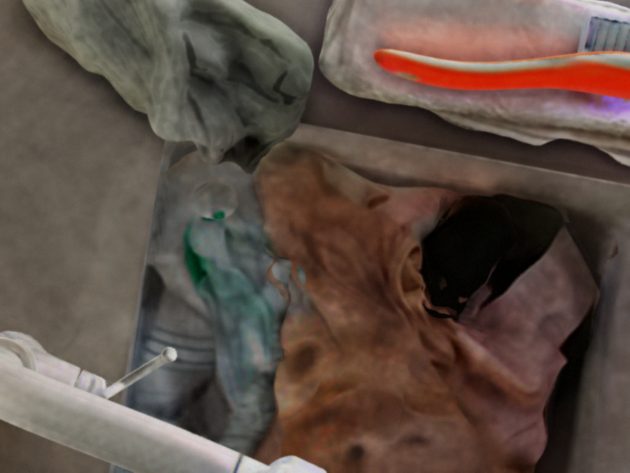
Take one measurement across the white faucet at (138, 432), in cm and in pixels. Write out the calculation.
Actual size ≈ 2.8 cm
Edges: (125, 468), (146, 414)
Size in pixels = √((146 - 125)² + (468 - 414)²) = 58 px
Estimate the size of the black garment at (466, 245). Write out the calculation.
Actual size ≈ 7.9 cm
Edges: (430, 295), (500, 201)
Size in pixels = √((500 - 430)² + (295 - 201)²) = 117 px
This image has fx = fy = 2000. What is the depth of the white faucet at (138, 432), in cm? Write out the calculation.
Depth = focal length × actual size / size in pixels = 2000 × 2.8 / 58 = 96.6 cm
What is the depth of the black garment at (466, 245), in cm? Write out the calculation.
Depth = focal length × actual size / size in pixels = 2000 × 7.9 / 117 = 135.0 cm
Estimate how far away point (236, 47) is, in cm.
119.6
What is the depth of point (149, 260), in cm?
130.3
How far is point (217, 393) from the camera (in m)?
1.305
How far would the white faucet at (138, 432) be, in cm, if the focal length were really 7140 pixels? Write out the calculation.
Depth = focal length × actual size / size in pixels = 7140 × 2.8 / 58 = 344.7 cm
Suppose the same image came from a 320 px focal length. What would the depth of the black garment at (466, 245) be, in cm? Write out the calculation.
Depth = focal length × actual size / size in pixels = 320 × 7.9 / 117 = 21.6 cm
